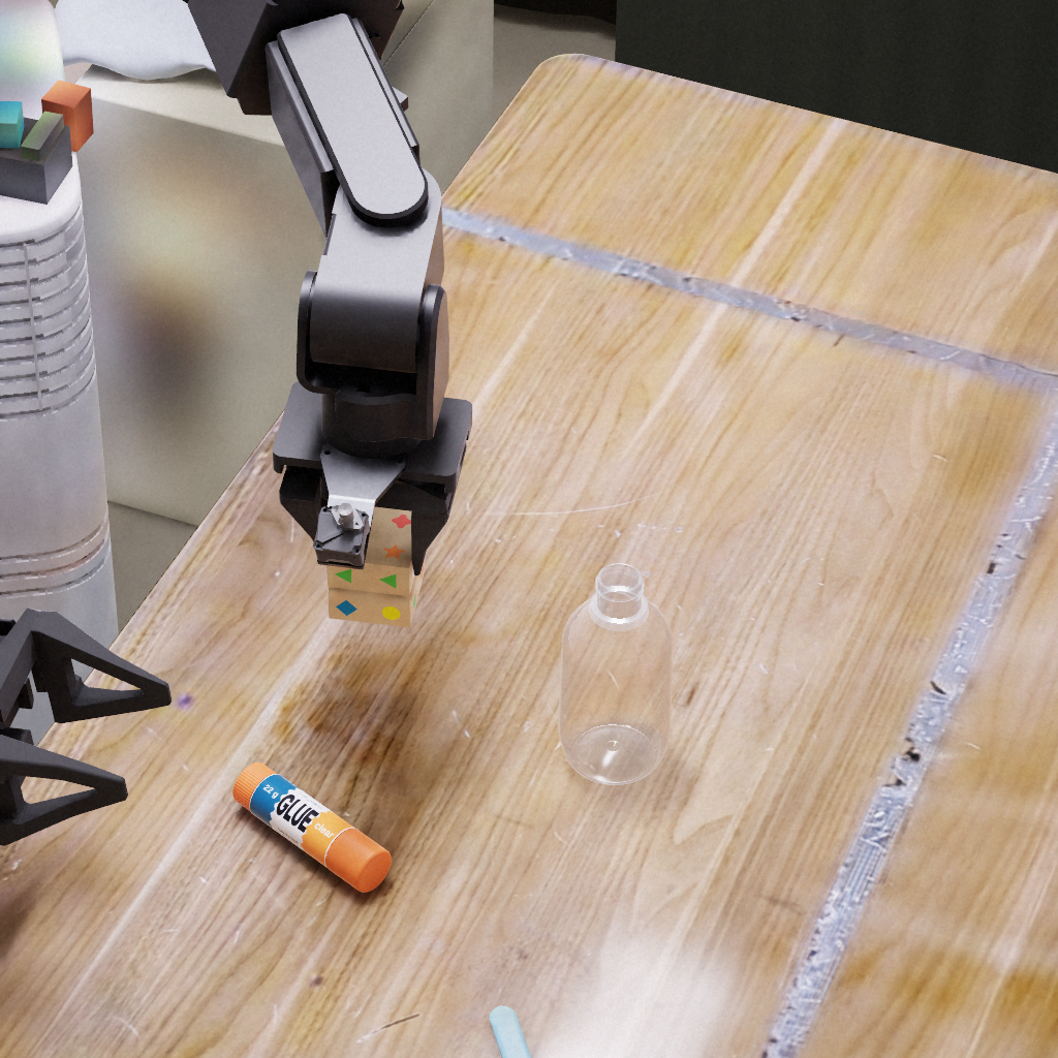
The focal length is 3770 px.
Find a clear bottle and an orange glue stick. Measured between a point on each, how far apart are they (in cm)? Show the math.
Clear bottle: at (631, 718), depth ≈ 210.4 cm
Orange glue stick: at (287, 806), depth ≈ 209.6 cm
Difference in the image plane ≈ 19.8 cm
Depth difference = 210.4 - 209.6 = 0.8 cm
Distance = sqrt(difference in the image plane^2 + depth difference^2) = sqrt(19.8^2 + 0.8^2) = 19.8 cm
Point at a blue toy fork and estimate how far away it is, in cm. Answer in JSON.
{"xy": [500, 1015], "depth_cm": 201.4}
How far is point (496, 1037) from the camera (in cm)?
200.3
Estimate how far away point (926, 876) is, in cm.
209.7
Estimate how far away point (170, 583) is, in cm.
227.0
